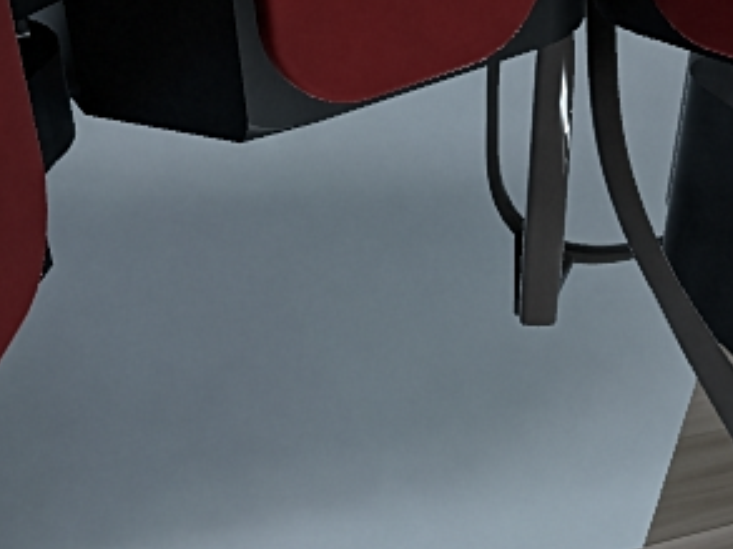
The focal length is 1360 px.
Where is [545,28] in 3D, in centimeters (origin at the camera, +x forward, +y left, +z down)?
(13.2, -1.8, -2.4)

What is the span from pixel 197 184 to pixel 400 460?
0.153m

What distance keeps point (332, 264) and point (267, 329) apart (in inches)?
1.19

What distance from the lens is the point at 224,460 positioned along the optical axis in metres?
0.477

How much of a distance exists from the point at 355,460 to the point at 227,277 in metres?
0.103

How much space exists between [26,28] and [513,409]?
0.430 meters

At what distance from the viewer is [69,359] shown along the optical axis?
42.7cm

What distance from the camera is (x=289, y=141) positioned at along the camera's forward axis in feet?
1.390

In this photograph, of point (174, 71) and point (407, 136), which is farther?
point (407, 136)

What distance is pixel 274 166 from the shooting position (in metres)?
0.426

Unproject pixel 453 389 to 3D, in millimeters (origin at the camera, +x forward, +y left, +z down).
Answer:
(512, -33, 43)

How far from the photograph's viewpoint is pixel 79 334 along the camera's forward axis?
0.424 metres

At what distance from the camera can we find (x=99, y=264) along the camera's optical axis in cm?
41.5

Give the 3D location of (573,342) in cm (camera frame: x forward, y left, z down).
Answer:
(53.0, -8.1, 2.7)

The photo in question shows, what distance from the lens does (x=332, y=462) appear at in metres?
0.501

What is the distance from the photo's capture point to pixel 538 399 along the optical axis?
1.762 feet

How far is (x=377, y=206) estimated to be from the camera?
0.452 metres

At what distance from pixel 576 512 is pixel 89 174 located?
0.283 meters

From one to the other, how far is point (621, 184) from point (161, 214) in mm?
280
